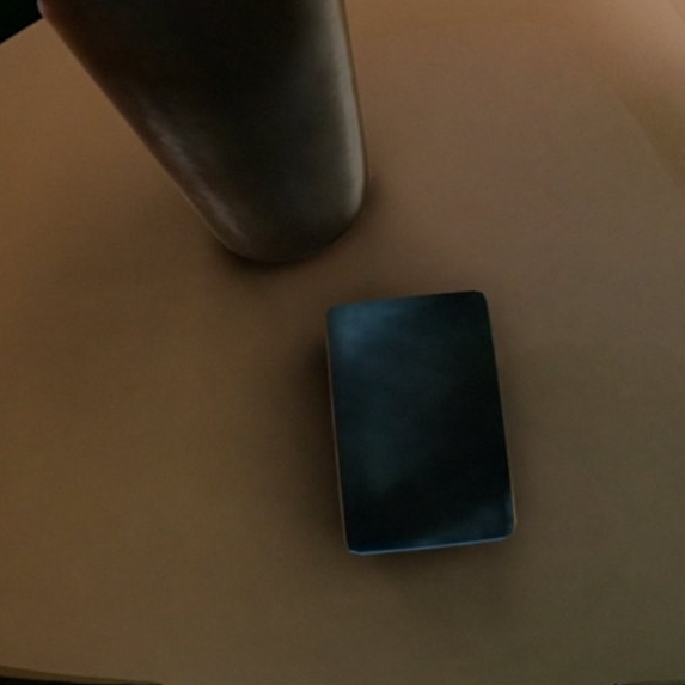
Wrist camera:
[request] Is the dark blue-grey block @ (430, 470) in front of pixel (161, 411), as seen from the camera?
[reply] Yes
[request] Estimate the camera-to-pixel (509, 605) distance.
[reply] Close to 15.9cm.
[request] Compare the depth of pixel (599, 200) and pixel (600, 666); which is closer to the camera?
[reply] Pixel (600, 666) is in front.
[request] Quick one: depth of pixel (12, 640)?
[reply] About 18.2cm.
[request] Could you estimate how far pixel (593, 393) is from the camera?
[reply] That's 17.5cm.
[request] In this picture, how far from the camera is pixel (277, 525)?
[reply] 17.9cm from the camera.
